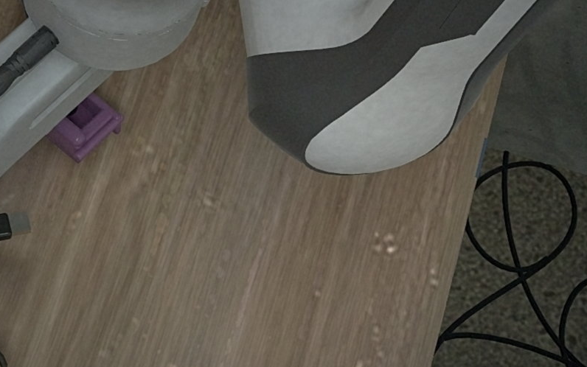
Prompt: How much larger is the depth of the spot at <456, 352> than that of the spot at <30, 177>?
Response: About 89 cm

Prompt: State how much farther from the camera the spot at <488, 279> is than the spot at <271, 191>.
Response: About 92 cm

Prompt: Kindly provide the distance between the spot at <3, 329> and the spot at <456, 352>.
Response: About 100 cm

Prompt: Would you say the spot at <425, 252> sits under 40 cm away from the camera?
Response: No

Prompt: From where this photo was taken, how far away is the spot at <3, 329>?
Response: About 97 cm

Prompt: Please verify whether the lens is less than 60 cm from the spot at <248, 161>.
Response: No

Prompt: Q: distance between the spot at <30, 177> and the spot at <271, 191>?
Response: About 14 cm

